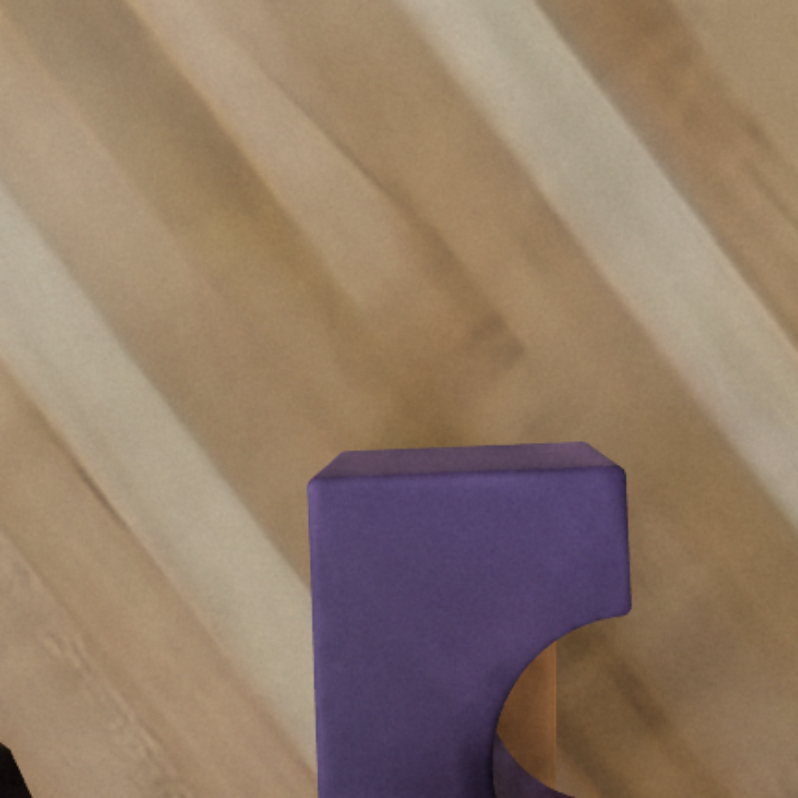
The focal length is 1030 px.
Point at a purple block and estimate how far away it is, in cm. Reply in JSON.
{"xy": [386, 525], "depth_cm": 12.7}
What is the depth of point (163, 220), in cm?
25.5
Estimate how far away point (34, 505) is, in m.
0.257
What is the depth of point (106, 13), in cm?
25.5
